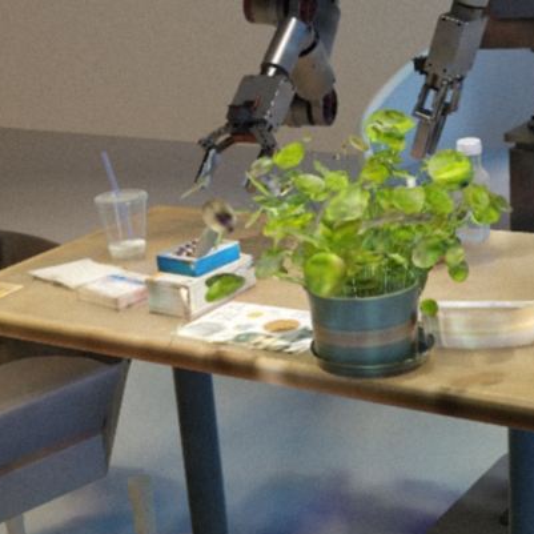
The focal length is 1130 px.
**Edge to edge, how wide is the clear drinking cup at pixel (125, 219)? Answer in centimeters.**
7

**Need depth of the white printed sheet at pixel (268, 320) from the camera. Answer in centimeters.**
159

